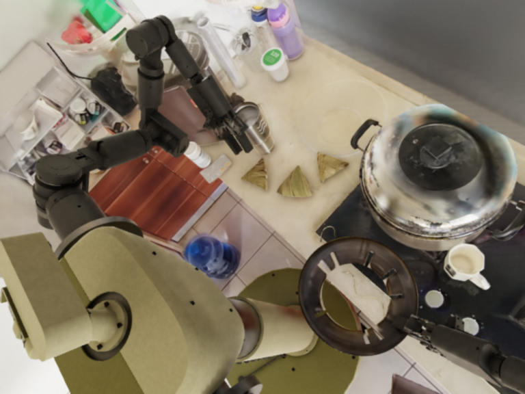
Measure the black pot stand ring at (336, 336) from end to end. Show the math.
Real span ≈ 25.6 cm
Edges: (317, 336), (398, 255)
Span in pixels = √((398 − 317)² + (336 − 255)²) = 115 px
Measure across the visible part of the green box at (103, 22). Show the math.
Real span ≈ 8.5 cm
Edges: (97, 29), (114, 10)
Span in pixels = √((114 − 97)² + (29 − 10)²) = 25 px
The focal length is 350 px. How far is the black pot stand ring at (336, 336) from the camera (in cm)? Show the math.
Distance from the camera = focal length × real span / span in pixels = 350 × 25.6 / 115 = 77.9 cm
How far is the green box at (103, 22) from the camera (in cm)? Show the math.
Distance from the camera = focal length × real span / span in pixels = 350 × 8.5 / 25 = 119.0 cm
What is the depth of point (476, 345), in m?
0.56
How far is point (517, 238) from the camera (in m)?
0.87
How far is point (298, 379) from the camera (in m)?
1.35
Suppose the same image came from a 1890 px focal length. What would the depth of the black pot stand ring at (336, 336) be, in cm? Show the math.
Distance from the camera = focal length × real span / span in pixels = 1890 × 25.6 / 115 = 420.7 cm
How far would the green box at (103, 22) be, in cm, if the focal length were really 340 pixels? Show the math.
Distance from the camera = focal length × real span / span in pixels = 340 × 8.5 / 25 = 115.6 cm
